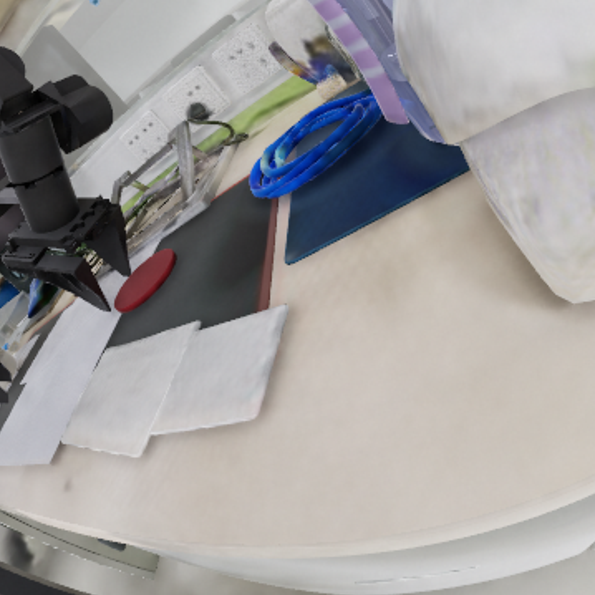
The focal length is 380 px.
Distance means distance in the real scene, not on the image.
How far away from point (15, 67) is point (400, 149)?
1.090 feet

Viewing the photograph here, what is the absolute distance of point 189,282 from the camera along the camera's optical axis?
30.6 cm

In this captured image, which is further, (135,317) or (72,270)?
(135,317)

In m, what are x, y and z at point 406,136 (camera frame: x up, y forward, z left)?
(0.114, 0.250, -0.083)

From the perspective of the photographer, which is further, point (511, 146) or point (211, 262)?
point (211, 262)

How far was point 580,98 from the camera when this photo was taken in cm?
7.6

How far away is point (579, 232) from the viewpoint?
0.081 meters

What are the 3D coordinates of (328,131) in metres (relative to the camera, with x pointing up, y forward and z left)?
(0.163, 0.350, -0.035)

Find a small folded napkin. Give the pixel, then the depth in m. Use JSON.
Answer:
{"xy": [216, 382], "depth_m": 0.191}

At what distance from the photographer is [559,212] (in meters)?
0.084

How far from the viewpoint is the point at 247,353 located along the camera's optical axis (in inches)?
7.57

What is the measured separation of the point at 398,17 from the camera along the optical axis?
0.132 metres

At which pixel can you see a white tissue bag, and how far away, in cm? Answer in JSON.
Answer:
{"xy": [585, 116], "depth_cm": 7.6}

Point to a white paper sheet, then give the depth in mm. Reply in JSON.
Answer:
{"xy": [22, 431], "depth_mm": 301}

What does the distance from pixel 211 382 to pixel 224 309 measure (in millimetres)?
63

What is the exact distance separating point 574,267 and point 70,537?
116.0cm

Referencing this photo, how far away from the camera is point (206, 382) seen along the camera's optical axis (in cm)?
19.6

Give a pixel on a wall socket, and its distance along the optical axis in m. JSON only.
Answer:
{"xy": [183, 98], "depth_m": 0.526}

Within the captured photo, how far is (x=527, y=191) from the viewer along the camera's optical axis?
0.093 m

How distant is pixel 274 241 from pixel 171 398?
5.12 inches

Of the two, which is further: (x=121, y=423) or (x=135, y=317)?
(x=135, y=317)
